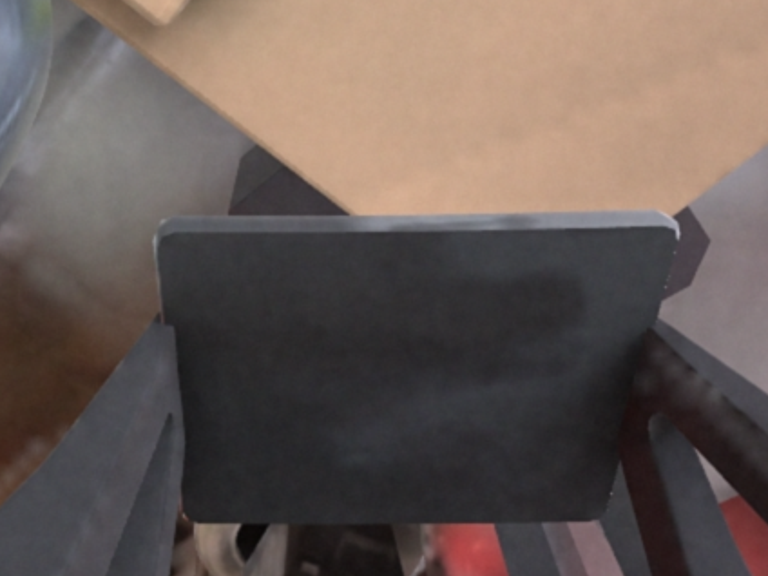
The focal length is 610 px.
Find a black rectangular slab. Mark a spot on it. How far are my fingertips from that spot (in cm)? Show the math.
Where the fingertips would meet: pixel (399, 333), depth ≈ 9.8 cm
Black rectangular slab: pixel (475, 325), depth ≈ 8.8 cm
Ahead = object depth − fingertip depth = 8.8 − 9.8 = -1.0 cm
Right of the fingertips ≈ 0.9 cm
Down from the fingertips ≈ -0.3 cm
Straight-line distance = √(ahead² + right² + down²) = √((-1.0)² + 0.9² + (-0.3)²) = 1.4 cm
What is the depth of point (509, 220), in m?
0.083
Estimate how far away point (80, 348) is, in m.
1.412
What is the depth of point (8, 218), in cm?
124.3
